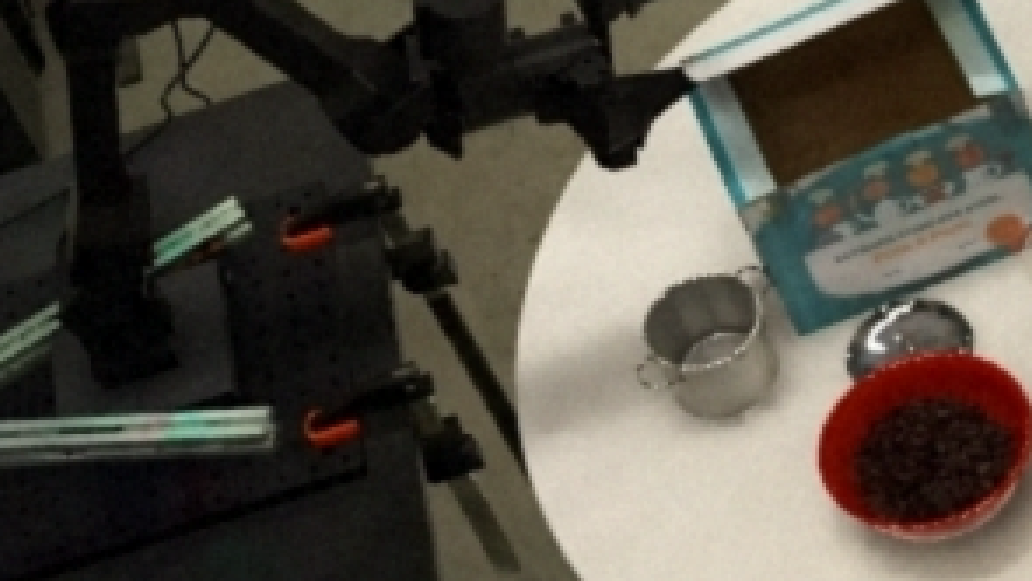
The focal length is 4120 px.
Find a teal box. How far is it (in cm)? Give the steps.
Location: (830, 190)
Edges: (735, 203), (1017, 86)
Apparent size = √((1017 - 735)² + (203 - 86)²) = 305 px
True size ≈ 22.9 cm
Distance from the camera = focal length · true size / apparent size = 4120 · 22.9 / 305 = 309.3 cm
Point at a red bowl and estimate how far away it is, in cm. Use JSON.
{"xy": [956, 383], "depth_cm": 307.2}
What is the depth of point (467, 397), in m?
4.26
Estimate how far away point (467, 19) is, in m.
2.95
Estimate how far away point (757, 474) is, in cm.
311.6
